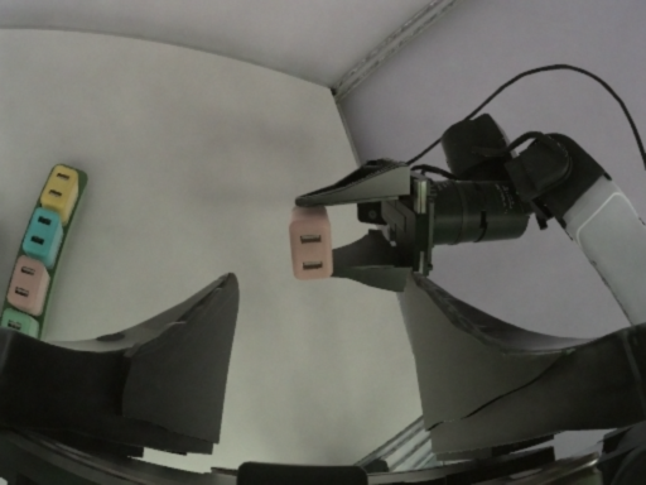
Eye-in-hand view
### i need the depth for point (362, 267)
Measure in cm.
23.0 centimeters or so.

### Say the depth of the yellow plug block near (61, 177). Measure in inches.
I'd estimate 8.6 inches.

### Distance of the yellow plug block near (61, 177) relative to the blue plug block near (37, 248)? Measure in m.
0.069 meters or so.

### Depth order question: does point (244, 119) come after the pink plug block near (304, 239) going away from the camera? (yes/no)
Yes.

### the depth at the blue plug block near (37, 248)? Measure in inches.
Around 7.4 inches.

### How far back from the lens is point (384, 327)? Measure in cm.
Approximately 52.5 centimeters.

